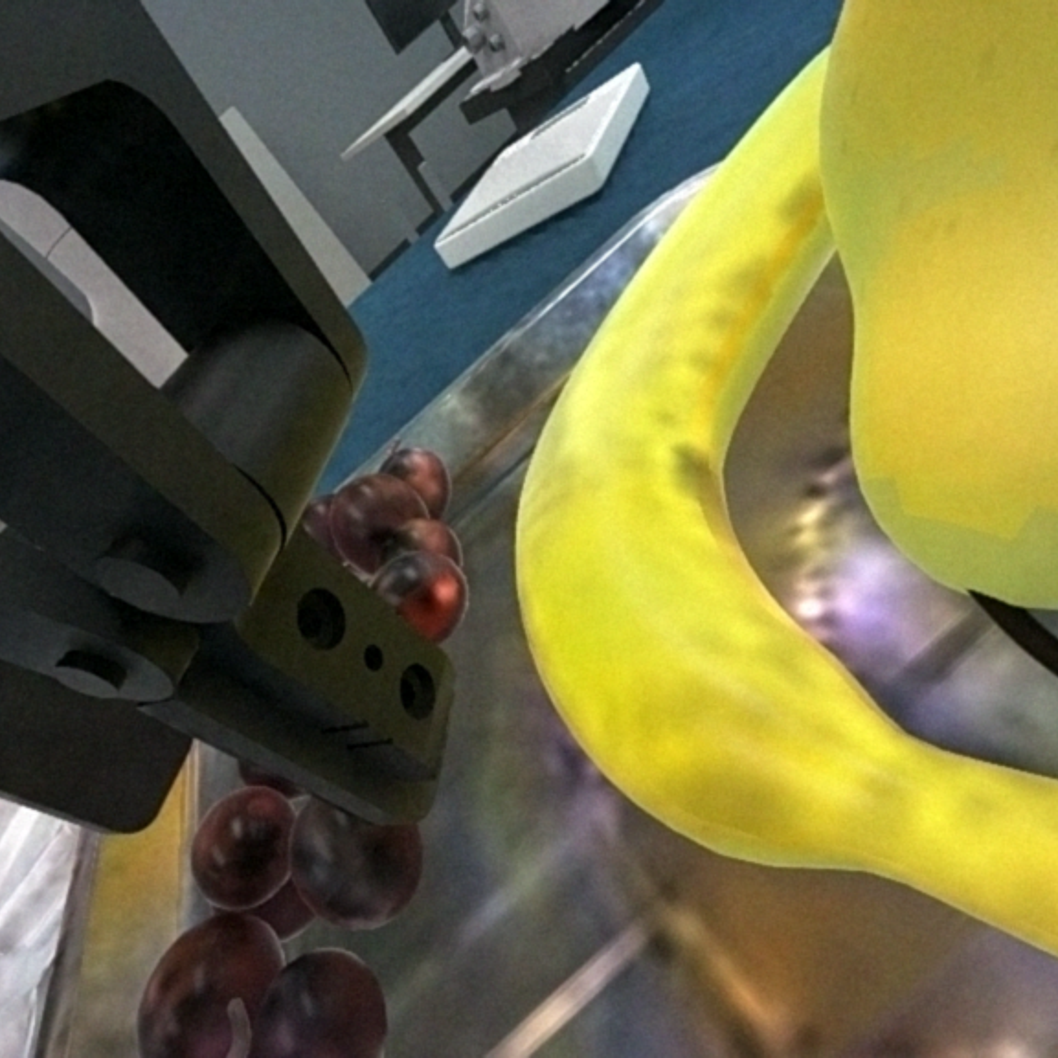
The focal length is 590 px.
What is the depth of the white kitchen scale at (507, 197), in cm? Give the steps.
Actual span ≈ 13.0 cm
Edges: (435, 247), (638, 111)
Span in the image = sqrt((638 - 435)^2 + (247 - 111)^2) = 244 px
Depth = focal length * actual span / span in the image = 590 * 13.0 / 244 = 31.4 cm
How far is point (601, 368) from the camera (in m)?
0.110
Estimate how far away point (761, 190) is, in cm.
11.5
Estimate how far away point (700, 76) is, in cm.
31.0
